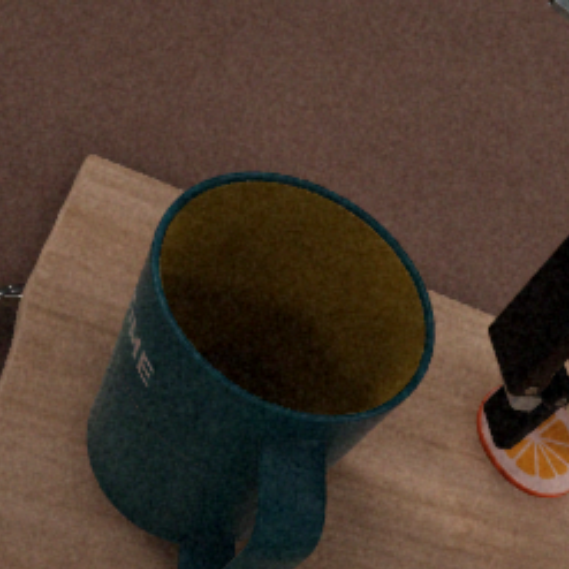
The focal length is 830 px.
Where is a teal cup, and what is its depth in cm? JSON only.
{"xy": [316, 351], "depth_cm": 28.7}
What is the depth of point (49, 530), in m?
0.253
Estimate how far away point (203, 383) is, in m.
0.198
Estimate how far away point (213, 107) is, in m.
0.421
